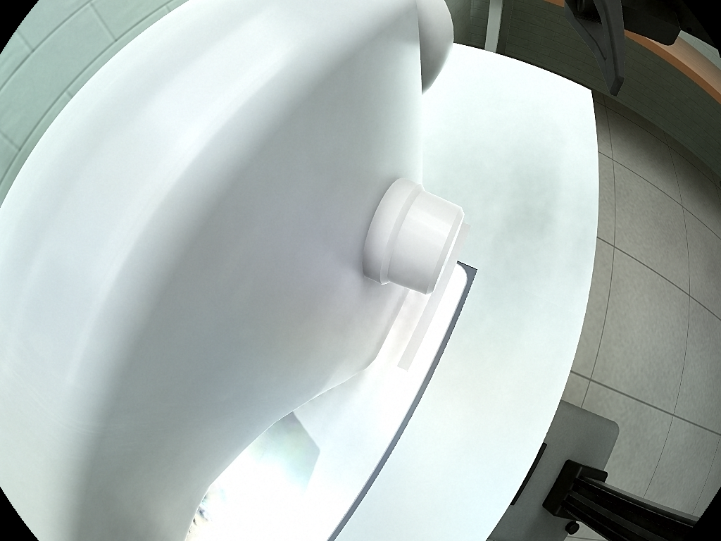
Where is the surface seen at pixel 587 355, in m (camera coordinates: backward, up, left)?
(-0.814, -0.316, -0.845)

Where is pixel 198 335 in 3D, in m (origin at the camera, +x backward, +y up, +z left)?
(-0.042, -0.011, 0.027)

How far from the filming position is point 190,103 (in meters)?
0.031

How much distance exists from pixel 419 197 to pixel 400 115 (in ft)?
0.095

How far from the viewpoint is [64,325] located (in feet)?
0.075

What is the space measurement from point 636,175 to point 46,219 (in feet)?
6.459

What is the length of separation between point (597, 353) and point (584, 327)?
11.8 cm

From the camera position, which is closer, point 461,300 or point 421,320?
point 421,320

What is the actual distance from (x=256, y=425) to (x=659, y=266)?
65.16 inches

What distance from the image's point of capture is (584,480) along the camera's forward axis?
0.432m

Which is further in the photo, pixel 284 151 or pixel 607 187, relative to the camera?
pixel 607 187

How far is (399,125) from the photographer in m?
0.082

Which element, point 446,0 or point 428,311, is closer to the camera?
point 428,311

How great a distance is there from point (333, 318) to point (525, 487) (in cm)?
87.0

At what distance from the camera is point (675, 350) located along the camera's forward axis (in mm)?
706

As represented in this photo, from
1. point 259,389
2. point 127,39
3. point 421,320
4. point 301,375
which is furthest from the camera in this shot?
point 127,39

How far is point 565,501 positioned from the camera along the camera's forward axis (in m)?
0.437

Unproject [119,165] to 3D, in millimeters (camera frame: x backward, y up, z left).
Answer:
(-27, 14, 32)

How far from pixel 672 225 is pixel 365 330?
188.3 centimetres

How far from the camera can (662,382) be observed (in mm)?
681

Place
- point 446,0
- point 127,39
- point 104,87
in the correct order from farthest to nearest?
point 446,0 → point 127,39 → point 104,87

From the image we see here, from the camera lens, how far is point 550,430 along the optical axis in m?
0.598

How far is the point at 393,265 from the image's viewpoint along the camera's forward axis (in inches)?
3.84
